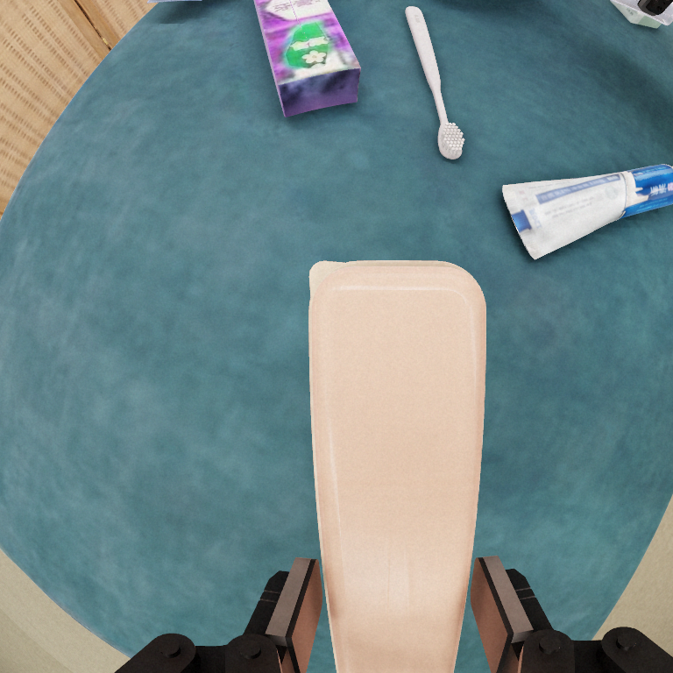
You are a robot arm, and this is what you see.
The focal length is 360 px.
Question: What's the lateral misalignment of the white toothbrush @ (417,26) relative to the jaws?
Answer: Right 2.2 cm

Question: What's the lateral misalignment of the purple toothpaste box @ (300,52) relative to the jaws?
Answer: Left 6.4 cm

Question: End effector frame, image vertical: up or down toward the purple toothpaste box @ (300,52)?
Answer: Up

Question: Is it an upward or downward move in the gripper's image to point at the white toothbrush @ (417,26)?
Answer: Up

